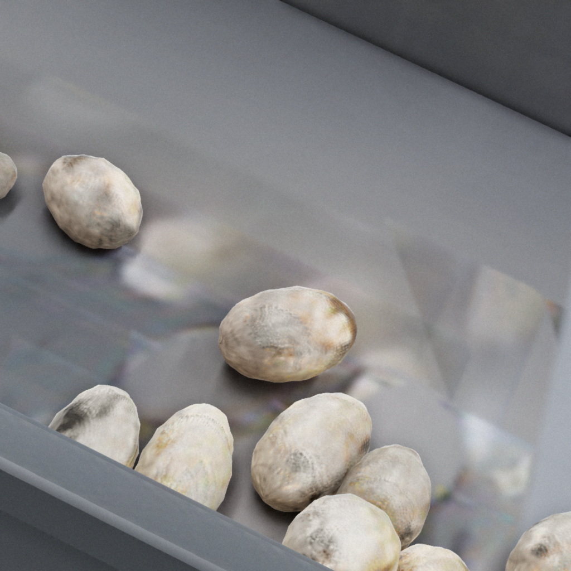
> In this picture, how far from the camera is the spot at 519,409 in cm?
~58.9 centimeters
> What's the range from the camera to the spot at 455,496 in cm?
~56.0 centimeters
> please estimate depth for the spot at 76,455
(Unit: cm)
~30.3 centimeters
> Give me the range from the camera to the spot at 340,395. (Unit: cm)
~55.0 centimeters
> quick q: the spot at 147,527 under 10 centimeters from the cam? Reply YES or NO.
NO
